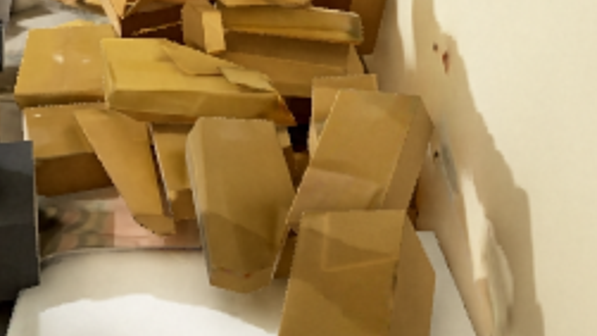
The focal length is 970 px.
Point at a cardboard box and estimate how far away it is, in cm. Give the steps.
Location: (210, 36)
Edge pixels: (183, 29), (358, 15)
Apparent span = √((358 - 183)² + (29 - 15)²) = 176 px
Physical span ≈ 22.9 cm
Depth = focal length · physical span / apparent span = 970 · 22.9 / 176 = 126.2 cm
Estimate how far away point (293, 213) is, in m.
0.94
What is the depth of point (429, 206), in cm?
114.4
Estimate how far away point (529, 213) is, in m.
0.84
